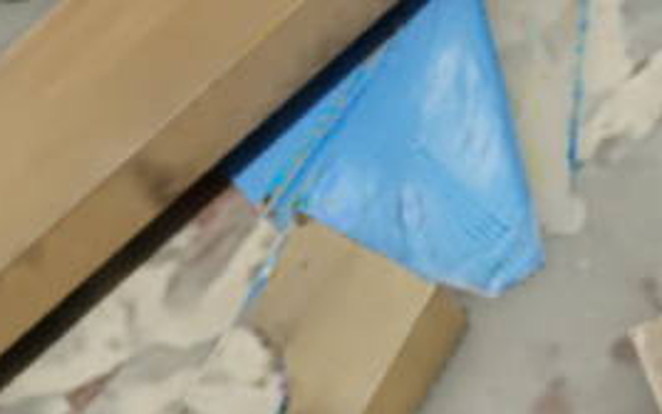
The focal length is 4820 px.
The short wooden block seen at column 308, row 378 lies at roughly 4.7 ft from the camera.
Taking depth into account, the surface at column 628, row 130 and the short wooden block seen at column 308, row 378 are 0.4 ft apart.
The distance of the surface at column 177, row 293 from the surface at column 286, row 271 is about 0.2 ft.
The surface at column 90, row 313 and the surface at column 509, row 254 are 0.4 ft apart.
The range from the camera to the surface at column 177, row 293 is 4.9 ft.
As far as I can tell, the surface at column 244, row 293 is 4.8 ft from the camera.
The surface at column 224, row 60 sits 4.7 ft from the camera.
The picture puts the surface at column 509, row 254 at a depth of 4.8 ft.
